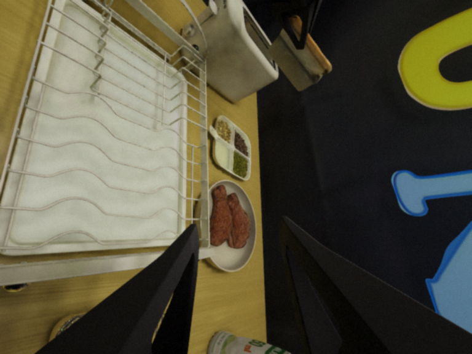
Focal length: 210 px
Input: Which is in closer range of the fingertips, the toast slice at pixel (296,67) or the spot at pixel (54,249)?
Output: The spot at pixel (54,249)
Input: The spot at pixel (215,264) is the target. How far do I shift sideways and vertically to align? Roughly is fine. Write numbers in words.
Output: Four centimetres to the left / twenty-eight centimetres down
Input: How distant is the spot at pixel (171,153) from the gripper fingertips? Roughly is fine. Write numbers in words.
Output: Thirty-four centimetres
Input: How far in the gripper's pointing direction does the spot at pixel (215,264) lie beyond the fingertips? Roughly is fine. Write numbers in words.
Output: Nineteen centimetres
